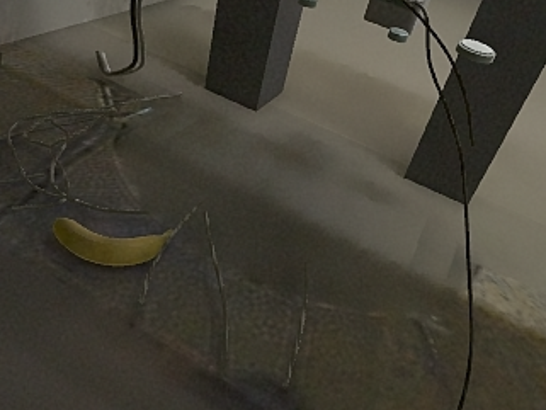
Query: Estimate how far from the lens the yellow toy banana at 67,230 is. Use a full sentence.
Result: Looking through the camera, the yellow toy banana at 67,230 is about 723 mm away.
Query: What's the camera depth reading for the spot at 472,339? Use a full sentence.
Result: The spot at 472,339 sits 626 mm from the camera.
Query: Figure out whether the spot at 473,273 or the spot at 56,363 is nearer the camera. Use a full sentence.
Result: Of the spot at 56,363 and the spot at 473,273, the one in front from the camera's view is the spot at 56,363.
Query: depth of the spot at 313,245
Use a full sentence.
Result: The distance from the camera to the spot at 313,245 is 852 mm.
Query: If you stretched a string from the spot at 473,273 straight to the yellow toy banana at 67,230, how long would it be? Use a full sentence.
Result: The straight-line distance between the spot at 473,273 and the yellow toy banana at 67,230 is 657 mm.
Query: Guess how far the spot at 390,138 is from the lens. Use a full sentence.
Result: From the look of it, the spot at 390,138 is 1196 mm from the camera.
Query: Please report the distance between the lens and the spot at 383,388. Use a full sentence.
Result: The camera's distance to the spot at 383,388 comes out to 671 mm.
